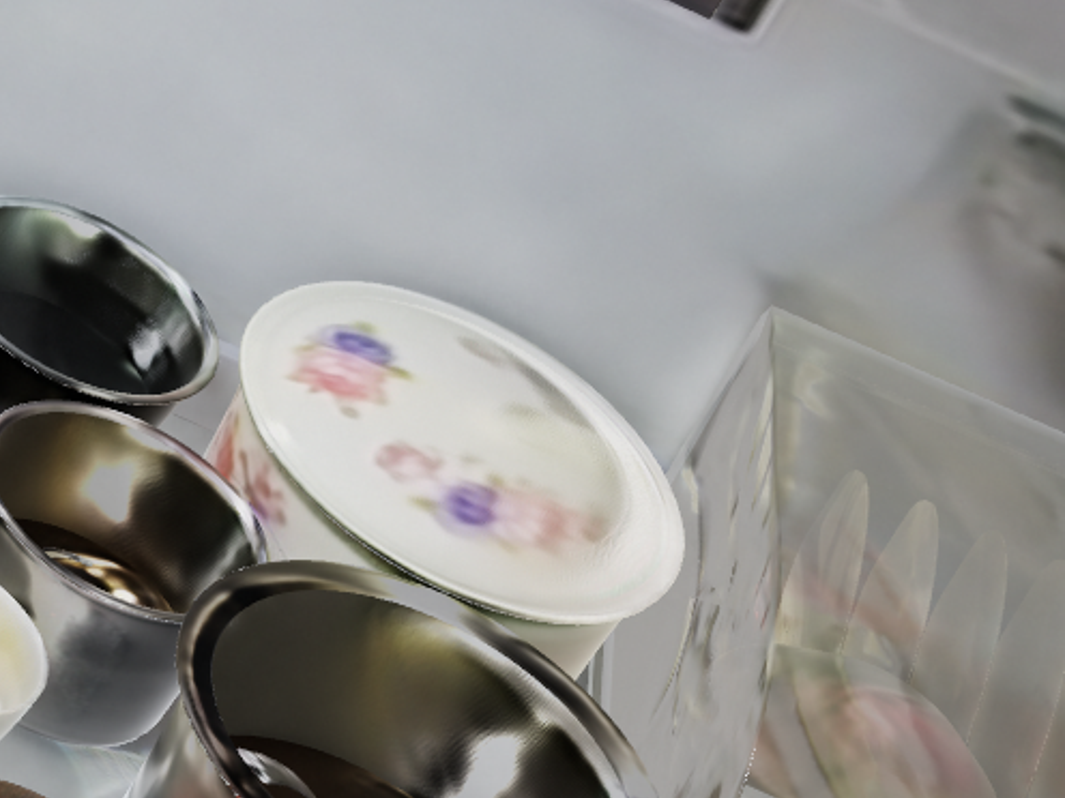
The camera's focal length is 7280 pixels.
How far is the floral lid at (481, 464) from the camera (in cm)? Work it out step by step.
Physical span ~ 26.8 cm
Endpoints: (247, 324), (673, 580)
Apparent span = sqrt((673 - 247)**2 + (580 - 324)**2) = 497 px
Depth = focal length * physical span / apparent span = 7280 * 26.8 / 497 = 392.6 cm
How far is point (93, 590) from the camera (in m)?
3.740
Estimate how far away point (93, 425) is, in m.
3.871
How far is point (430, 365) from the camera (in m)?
3.941
